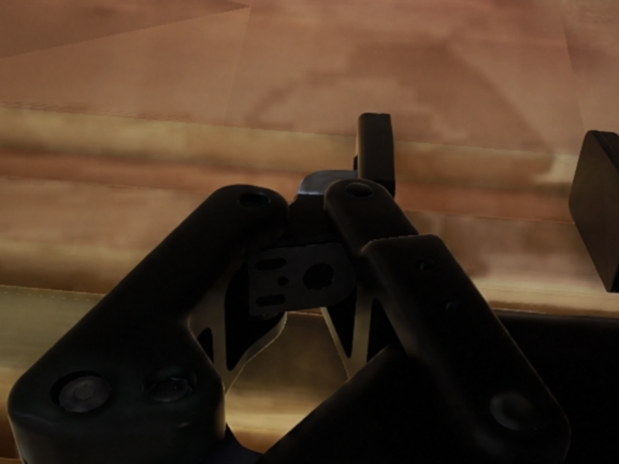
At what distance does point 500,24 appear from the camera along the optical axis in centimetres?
20.8

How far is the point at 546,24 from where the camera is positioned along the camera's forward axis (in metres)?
0.209

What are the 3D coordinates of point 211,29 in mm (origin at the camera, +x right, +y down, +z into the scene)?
(-29, -60, 204)

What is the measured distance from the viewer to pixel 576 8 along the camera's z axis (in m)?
0.214

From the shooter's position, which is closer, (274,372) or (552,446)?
(552,446)

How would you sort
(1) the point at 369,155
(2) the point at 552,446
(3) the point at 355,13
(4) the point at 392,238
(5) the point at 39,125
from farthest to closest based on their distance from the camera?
(3) the point at 355,13 → (5) the point at 39,125 → (1) the point at 369,155 → (4) the point at 392,238 → (2) the point at 552,446

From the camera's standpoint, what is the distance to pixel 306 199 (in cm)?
12.9

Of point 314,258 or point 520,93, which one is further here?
point 520,93

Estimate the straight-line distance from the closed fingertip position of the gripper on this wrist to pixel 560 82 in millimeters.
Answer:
46

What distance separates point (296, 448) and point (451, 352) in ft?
0.069

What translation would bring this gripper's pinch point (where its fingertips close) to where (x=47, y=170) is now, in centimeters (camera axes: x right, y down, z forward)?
(-11.1, 0.3, 1.9)

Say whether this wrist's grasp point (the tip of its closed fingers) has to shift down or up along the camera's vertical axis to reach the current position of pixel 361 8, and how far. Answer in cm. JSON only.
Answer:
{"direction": "up", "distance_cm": 5.0}

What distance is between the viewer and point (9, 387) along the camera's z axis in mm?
146

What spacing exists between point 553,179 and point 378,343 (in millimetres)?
99

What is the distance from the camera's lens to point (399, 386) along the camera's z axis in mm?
85

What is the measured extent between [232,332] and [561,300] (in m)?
0.079

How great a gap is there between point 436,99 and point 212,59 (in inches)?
2.52

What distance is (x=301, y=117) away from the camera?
0.182 metres

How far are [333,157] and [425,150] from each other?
24mm

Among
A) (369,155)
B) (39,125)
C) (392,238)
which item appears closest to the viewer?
(392,238)

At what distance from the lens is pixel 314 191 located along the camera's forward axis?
0.431ft

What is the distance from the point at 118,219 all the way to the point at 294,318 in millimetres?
48

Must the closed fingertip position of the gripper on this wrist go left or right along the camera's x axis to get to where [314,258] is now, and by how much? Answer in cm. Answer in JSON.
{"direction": "left", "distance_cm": 4.1}

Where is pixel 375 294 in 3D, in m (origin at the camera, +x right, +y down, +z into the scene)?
(0.010, 0.009, 0.098)

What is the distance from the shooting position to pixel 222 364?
0.111m

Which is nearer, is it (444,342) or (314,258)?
(444,342)

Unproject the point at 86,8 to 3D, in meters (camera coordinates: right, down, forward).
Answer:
(-0.066, -0.067, 0.208)
